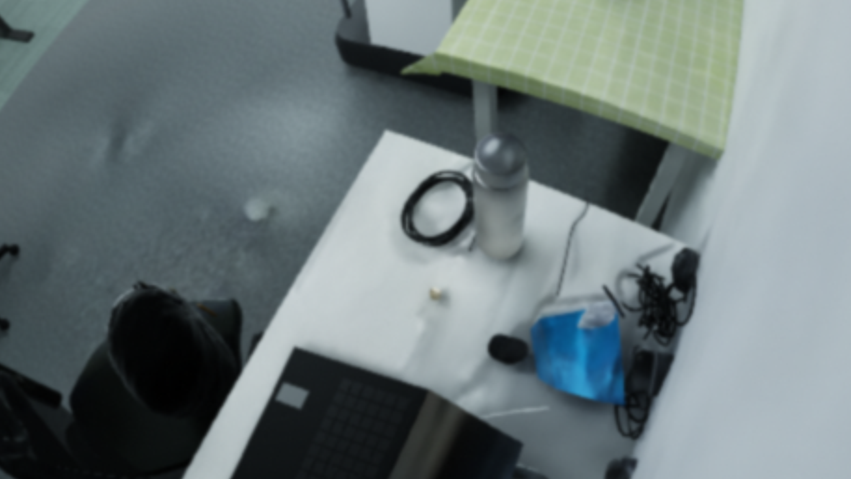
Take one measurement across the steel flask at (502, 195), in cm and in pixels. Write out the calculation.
True size ≈ 7.2 cm
Edge pixels: (473, 195), (526, 195)
Size in pixels = 526 - 473 = 53 px
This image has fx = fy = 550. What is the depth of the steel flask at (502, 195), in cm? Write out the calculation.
Distance from the camera = focal length · true size / size in pixels = 550 · 7.2 / 53 = 74.7 cm
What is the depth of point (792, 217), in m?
0.424
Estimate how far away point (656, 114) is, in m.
0.911
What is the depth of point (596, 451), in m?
0.744
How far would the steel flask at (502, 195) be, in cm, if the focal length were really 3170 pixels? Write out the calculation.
Distance from the camera = focal length · true size / size in pixels = 3170 · 7.2 / 53 = 430.6 cm
